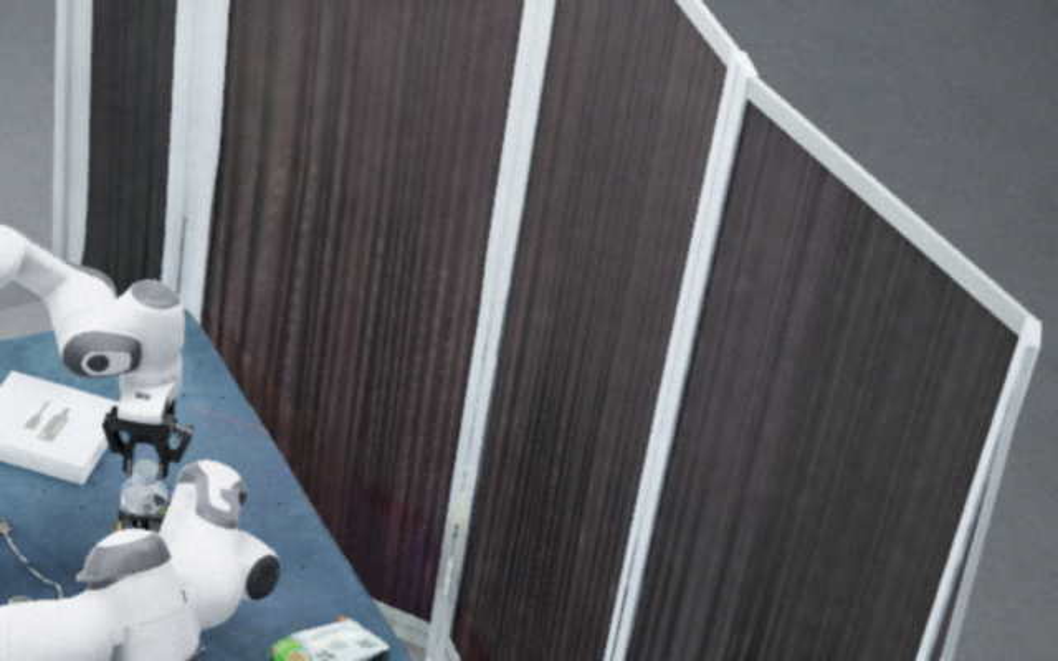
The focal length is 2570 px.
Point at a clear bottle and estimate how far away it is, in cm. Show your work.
Location: (136, 496)
Edge pixels: (120, 494), (168, 500)
Size in the image = √((168 − 120)² + (500 − 494)²) = 48 px
True size ≈ 7.2 cm
Depth = focal length × true size / size in the image = 2570 × 7.2 / 48 = 385.5 cm
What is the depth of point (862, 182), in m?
3.202
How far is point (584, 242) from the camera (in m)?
3.953
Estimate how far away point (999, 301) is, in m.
3.043
